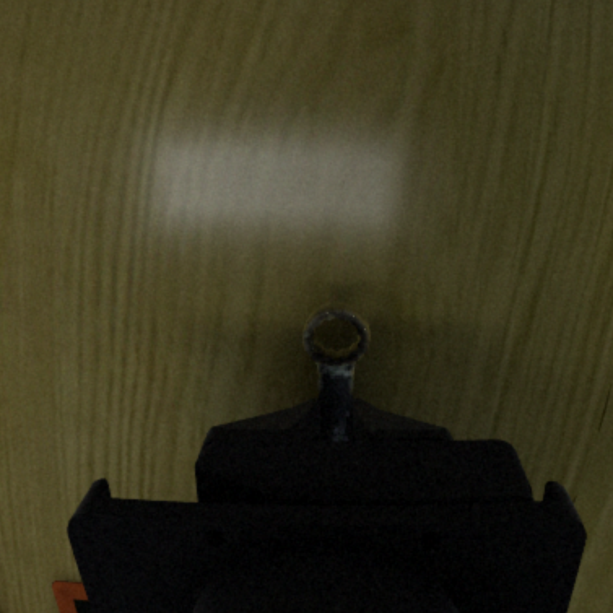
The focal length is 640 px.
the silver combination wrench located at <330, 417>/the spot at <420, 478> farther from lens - the silver combination wrench located at <330, 417>
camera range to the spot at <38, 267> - 23.7 cm
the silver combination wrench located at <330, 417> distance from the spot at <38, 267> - 12.7 cm
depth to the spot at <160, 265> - 23.3 cm
